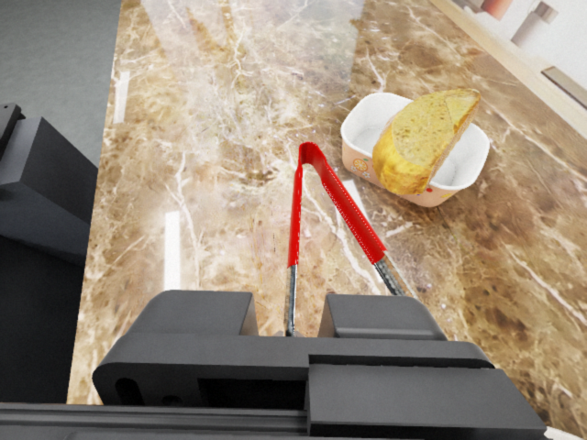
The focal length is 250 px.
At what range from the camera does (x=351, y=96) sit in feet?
1.41

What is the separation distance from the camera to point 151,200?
0.34 metres

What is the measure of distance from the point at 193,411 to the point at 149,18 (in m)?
0.79

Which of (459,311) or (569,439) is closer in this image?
(569,439)

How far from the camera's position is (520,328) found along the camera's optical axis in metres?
0.25

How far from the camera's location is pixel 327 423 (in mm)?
31

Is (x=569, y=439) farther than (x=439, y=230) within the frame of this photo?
No

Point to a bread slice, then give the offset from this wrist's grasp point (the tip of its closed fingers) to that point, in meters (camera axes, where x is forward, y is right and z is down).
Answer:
(442,122), offset (0.127, 0.169, -0.179)

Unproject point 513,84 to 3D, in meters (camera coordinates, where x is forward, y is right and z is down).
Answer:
(0.435, 0.379, -0.233)

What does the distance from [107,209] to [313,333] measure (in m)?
0.30

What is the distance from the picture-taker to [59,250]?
0.53 metres

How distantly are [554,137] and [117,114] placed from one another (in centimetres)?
68.5

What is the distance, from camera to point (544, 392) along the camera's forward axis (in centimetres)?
22.8

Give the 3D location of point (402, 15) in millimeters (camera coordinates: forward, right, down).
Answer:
(555, 240, -452)

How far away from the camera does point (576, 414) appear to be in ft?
0.72

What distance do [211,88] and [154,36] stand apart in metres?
0.23

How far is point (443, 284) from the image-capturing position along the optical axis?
276 mm

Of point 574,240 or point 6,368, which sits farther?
point 6,368
